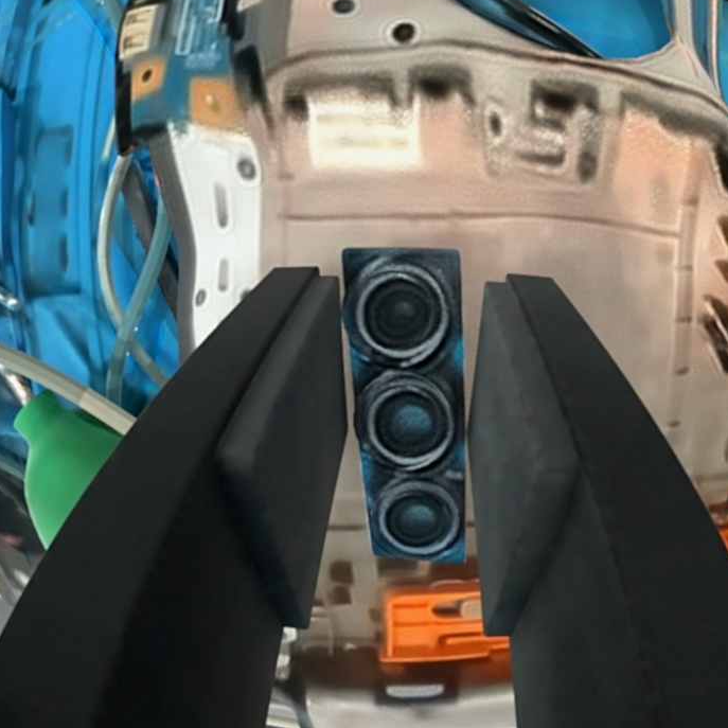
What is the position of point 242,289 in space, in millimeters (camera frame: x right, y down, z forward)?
(-27, -17, 97)

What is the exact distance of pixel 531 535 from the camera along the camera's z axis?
3.0 centimetres

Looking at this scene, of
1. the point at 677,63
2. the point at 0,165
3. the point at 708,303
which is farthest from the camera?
the point at 0,165

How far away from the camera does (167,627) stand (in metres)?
0.02

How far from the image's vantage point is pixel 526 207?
0.300 ft

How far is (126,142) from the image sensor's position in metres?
0.08

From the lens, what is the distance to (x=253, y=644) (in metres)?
0.03

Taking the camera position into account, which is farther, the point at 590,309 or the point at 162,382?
the point at 162,382

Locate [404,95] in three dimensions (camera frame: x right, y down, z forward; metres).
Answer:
(0.006, -0.053, 0.077)

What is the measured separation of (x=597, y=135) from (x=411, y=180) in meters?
0.04

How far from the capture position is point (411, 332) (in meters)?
0.07

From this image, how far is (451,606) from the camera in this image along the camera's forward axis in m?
0.10

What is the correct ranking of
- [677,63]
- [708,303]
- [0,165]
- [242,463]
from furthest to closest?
[0,165] > [708,303] > [677,63] > [242,463]

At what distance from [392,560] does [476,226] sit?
8.3 centimetres

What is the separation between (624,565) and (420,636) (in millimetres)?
107

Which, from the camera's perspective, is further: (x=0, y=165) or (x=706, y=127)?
(x=0, y=165)

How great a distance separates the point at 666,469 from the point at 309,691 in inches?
4.50

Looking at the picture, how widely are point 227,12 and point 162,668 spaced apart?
10.9 cm

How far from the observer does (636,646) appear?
0.051 ft

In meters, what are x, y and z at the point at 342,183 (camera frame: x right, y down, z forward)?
(-0.005, -0.039, 0.093)

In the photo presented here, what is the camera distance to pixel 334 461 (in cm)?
6.0

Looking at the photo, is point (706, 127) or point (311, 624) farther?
point (311, 624)

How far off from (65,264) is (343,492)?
0.391 ft
